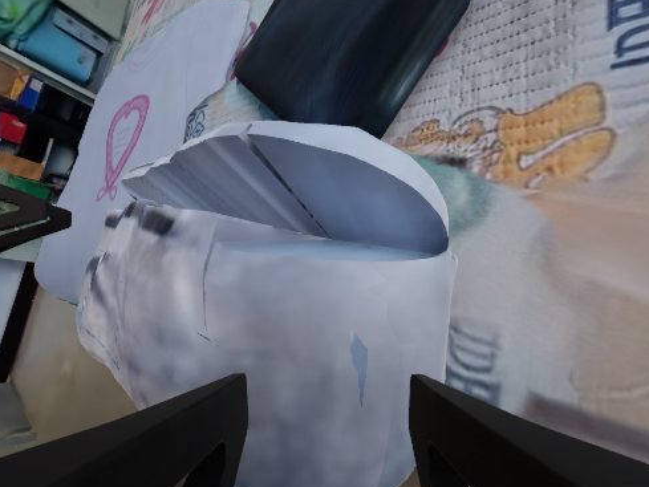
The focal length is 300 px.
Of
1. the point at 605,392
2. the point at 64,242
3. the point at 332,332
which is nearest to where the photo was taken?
the point at 332,332

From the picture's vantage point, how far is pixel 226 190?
18.7cm

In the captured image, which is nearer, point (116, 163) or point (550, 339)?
point (550, 339)

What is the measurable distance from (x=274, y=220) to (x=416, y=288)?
0.12 m

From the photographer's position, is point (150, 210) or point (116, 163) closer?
point (150, 210)

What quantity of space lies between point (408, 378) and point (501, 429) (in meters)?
0.09

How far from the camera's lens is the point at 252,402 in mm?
117

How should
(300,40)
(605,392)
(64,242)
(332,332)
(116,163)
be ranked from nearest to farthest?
(332,332)
(605,392)
(300,40)
(116,163)
(64,242)

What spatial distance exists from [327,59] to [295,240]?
0.22 m

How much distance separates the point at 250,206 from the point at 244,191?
17mm

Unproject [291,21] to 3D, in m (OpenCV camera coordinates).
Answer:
(-0.035, -0.245, 0.344)

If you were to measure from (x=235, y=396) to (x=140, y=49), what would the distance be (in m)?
0.91

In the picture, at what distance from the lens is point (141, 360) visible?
0.14 m

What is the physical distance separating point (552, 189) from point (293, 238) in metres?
0.16

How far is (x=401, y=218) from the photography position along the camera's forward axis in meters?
0.13

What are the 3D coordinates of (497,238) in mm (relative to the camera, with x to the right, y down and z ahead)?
(115, -3, 197)

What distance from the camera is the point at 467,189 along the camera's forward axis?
0.21 metres

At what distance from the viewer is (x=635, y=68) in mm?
171

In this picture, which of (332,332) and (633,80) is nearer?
(332,332)

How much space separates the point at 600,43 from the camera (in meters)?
0.18

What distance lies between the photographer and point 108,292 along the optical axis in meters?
0.18

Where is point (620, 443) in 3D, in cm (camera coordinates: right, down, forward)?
(15.1, 10.2, 14.5)

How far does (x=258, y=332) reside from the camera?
0.12m
